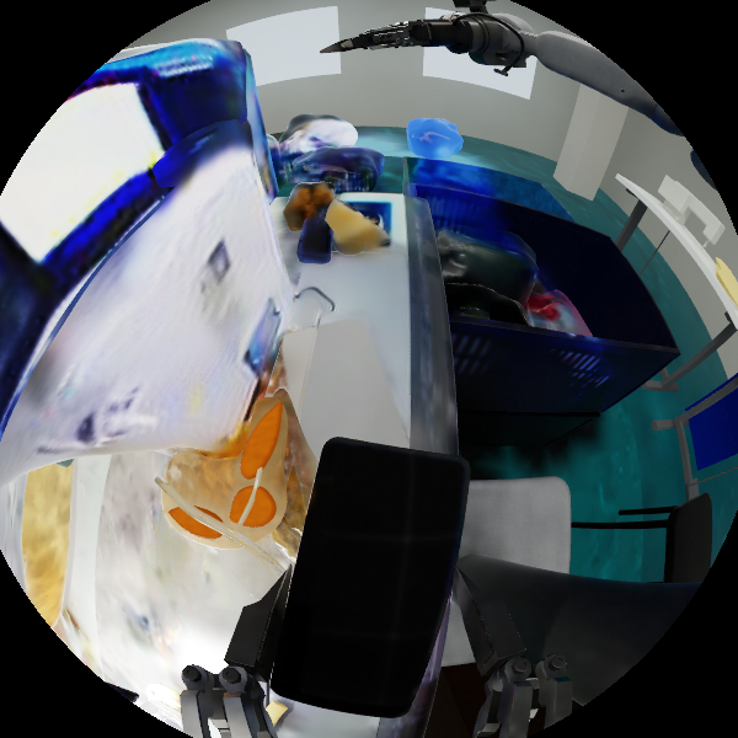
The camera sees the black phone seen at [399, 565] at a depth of 99 mm.
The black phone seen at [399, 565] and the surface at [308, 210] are 351 mm apart.
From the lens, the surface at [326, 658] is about 75 mm away.
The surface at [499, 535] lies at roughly 500 mm from the camera.
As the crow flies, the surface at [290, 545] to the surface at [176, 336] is 135 mm.
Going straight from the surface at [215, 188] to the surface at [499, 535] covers 715 mm.
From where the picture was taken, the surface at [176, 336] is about 101 mm away.
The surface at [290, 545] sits 141 mm from the camera.
